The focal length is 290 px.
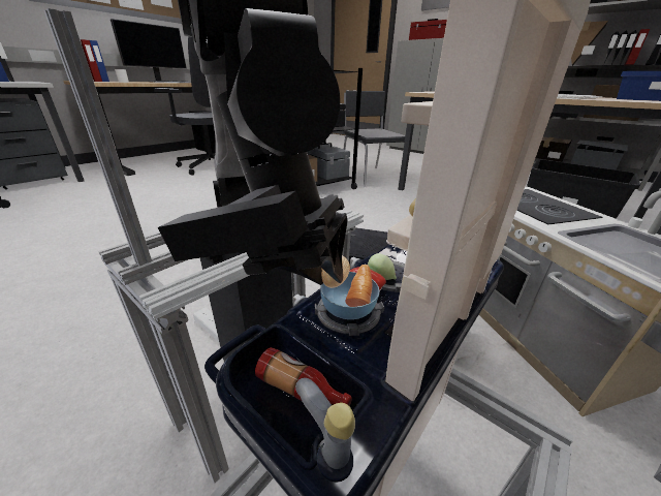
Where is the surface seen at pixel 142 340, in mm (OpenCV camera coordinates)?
(-372, 183, 580)

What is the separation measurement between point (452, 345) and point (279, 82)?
318 mm

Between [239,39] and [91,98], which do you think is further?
[91,98]

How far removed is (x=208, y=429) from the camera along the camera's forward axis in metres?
0.585

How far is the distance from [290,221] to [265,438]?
191 millimetres

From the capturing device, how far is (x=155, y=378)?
0.643 metres

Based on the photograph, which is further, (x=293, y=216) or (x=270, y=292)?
(x=270, y=292)

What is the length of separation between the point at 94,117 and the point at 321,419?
43.2 centimetres

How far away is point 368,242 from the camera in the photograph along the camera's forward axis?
93.5 cm

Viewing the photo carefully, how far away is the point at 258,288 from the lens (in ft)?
2.038

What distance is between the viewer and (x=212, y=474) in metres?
0.629

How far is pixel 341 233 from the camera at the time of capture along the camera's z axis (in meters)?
0.316

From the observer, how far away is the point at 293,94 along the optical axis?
0.157 metres

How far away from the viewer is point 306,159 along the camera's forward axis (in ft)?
0.796

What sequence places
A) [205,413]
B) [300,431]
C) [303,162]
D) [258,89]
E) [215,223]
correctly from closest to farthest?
[258,89], [215,223], [303,162], [300,431], [205,413]

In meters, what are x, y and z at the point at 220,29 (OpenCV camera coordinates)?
(-0.074, -0.147, 0.197)

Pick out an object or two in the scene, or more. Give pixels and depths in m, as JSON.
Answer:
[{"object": "tap", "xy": [339, 442], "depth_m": 0.204}, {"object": "light green round fruit toy", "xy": [382, 261], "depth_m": 0.412}, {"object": "carrot", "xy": [360, 283], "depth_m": 0.355}]

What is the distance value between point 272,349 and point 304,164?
0.195 meters
